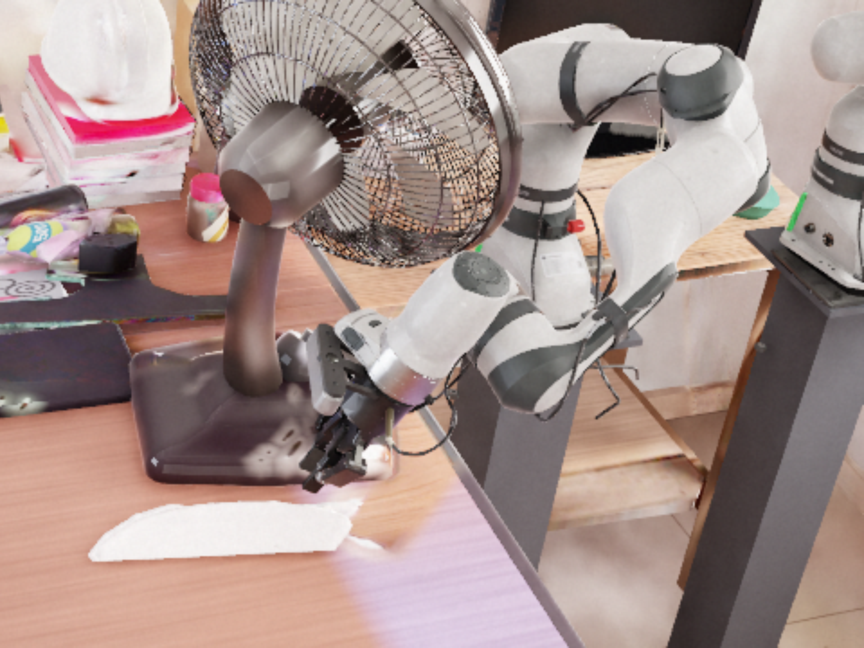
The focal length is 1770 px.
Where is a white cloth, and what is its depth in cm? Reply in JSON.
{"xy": [204, 531], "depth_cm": 219.0}
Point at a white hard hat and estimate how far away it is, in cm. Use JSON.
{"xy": [125, 45], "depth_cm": 272.6}
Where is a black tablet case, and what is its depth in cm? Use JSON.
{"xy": [65, 375], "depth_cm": 241.7}
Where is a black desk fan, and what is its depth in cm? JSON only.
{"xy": [251, 411], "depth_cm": 232.1}
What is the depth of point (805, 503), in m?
3.013
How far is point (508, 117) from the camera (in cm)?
209.0
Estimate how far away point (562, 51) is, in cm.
235.2
